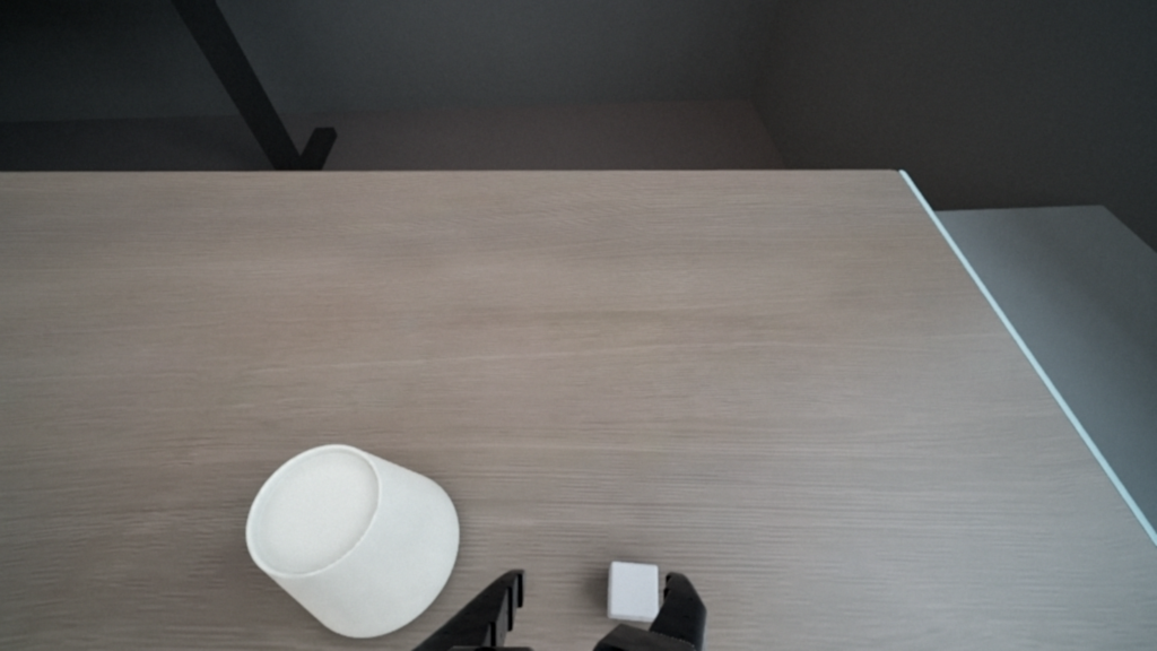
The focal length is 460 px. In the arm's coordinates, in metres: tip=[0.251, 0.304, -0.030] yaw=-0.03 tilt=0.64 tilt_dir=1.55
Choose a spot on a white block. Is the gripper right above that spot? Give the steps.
White block: at (635, 604)
Spot straight below the gripper: (572, 593)
Gap right in the picture ~ 0.026 m
Gap up in the picture ~ -0.005 m
Picture right, in the arm's axes = (cos(yaw), sin(yaw)) = (cos(-0.03), sin(-0.03)) = (1.000, -0.030)
Picture up, in the arm's axes = (-sin(yaw), cos(yaw)) = (0.030, 1.000)
Move = gap right * picture right + gap up * picture up = 0.026 * (1.000, -0.030) + (-0.005) * (0.030, 1.000) = (0.026, -0.006) m
New position = tip + move = (0.251, 0.304) + (0.026, -0.006) = (0.277, 0.298) m
Length of the move = sqrt(0.026**2 + (-0.006)**2) = 0.027 m
Lined up (within 0.02 m)? 0.027 >= 0.02, so no
